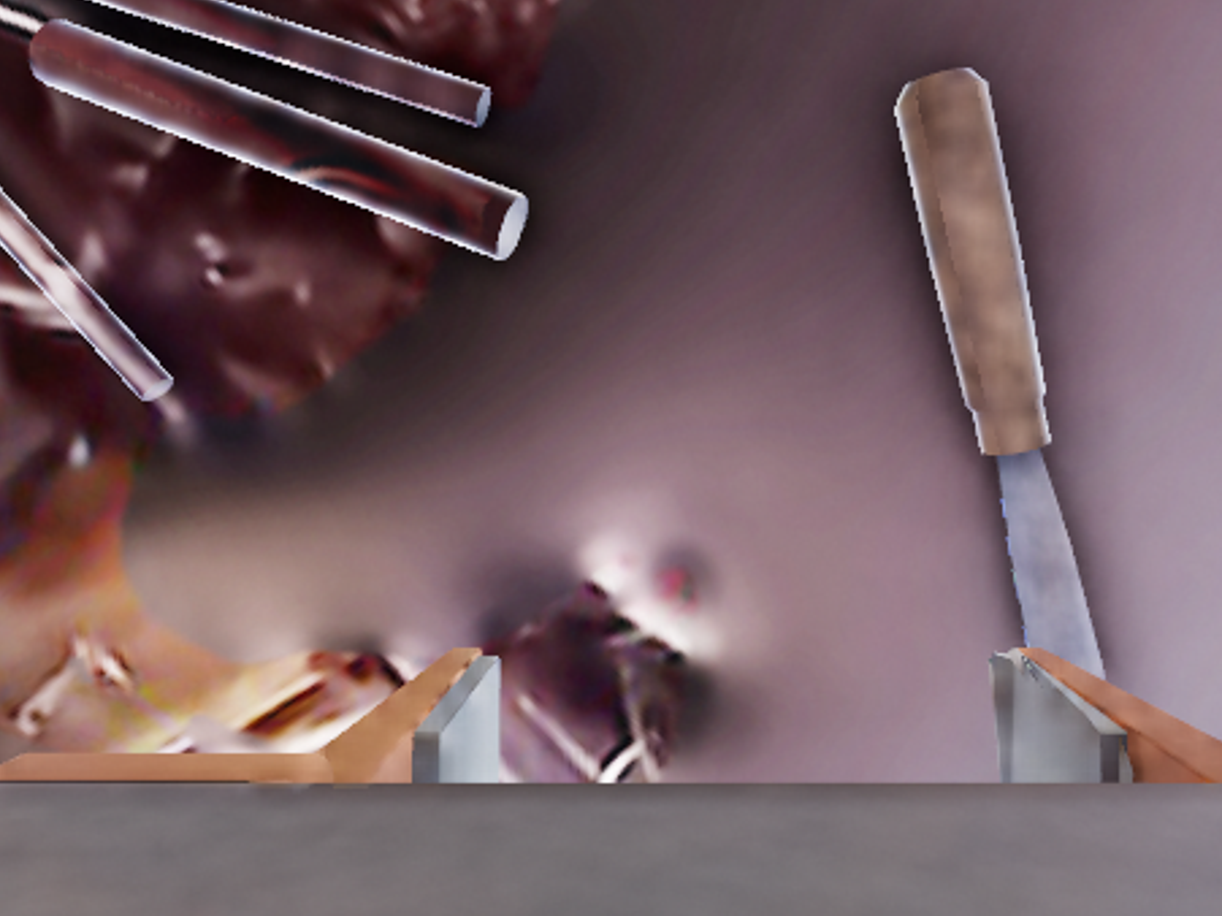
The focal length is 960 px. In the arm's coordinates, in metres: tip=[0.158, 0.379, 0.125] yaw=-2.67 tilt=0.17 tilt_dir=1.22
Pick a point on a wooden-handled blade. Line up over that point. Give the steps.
Wooden-handled blade: at (1012, 361)
Where the gripper would land: (779, 487)
Gap right in the picture ≈ 0.071 m
Gap up in the picture ≈ 0.045 m
Picture right, in the arm's axes = (cos(yaw), sin(yaw)) = (cos(-2.67), sin(-2.67)) = (-0.891, -0.454)
Picture up, in the arm's axes = (-sin(yaw), cos(yaw)) = (0.454, -0.891)
Move = gap right × picture right + gap up × picture up = 0.071 × (-0.891, -0.454) + 0.045 × (0.454, -0.891) = (-0.043, -0.072) m
Goal = tip + move = (0.158, 0.379) + (-0.043, -0.072) = (0.115, 0.307) m
Length of the move = √((-0.043)² + (-0.072)²) = 0.084 m
Lined up already (within 0.02 m)? 0.084 ≥ 0.02, so no
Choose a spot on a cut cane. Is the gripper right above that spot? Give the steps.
Cut cane: at (350, 172)
Where the gripper would land: (779, 487)
Gap right in the picture ≈ -0.143 m
Gap up in the picture ≈ 0.109 m
Picture right, in the arm's axes = (cos(yaw), sin(yaw)) = (cos(-2.67), sin(-2.67)) = (-0.891, -0.454)
Picture up, in the arm's axes = (-sin(yaw), cos(yaw)) = (0.454, -0.891)
Move = gap right × picture right + gap up × picture up = -0.143 × (-0.891, -0.454) + 0.109 × (0.454, -0.891) = (0.177, -0.032) m
Goal = tip + move = (0.158, 0.379) + (0.177, -0.032) = (0.335, 0.347) m
Length of the move = √(0.177² + (-0.032)²) = 0.180 m
Lined up (within 0.02 m)? 0.180 ≥ 0.02, so no
